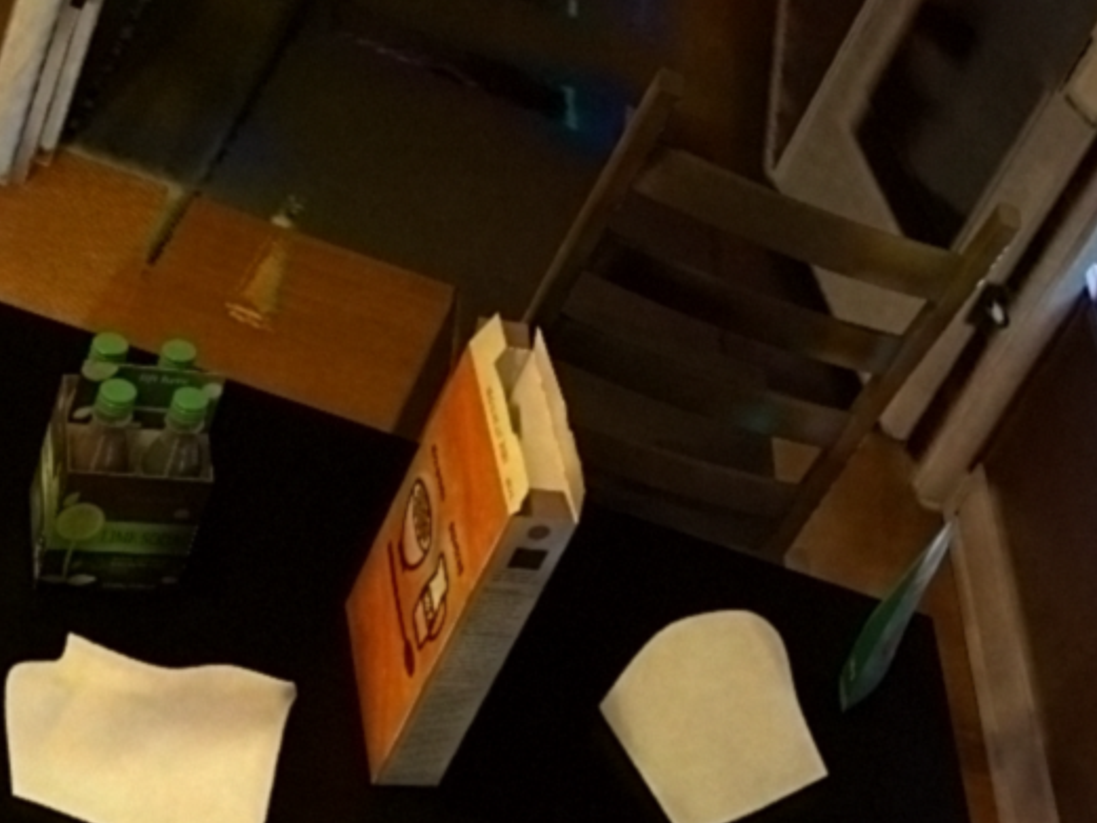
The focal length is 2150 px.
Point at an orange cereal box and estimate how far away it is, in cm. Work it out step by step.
Pixel: (472, 588)
Opposite edges: (368, 762), (552, 370)
Apparent span = sqrt((552 - 368)^2 + (762 - 370)^2) = 433 px
Physical span: about 33.5 cm
Distance = focal length * physical span / apparent span = 2150 * 33.5 / 433 = 166.3 cm
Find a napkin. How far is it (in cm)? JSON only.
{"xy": [693, 748], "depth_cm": 181.5}
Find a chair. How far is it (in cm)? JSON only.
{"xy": [636, 449], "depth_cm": 242.4}
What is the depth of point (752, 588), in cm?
204.4
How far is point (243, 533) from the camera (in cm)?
177.9
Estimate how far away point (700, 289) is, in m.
2.264
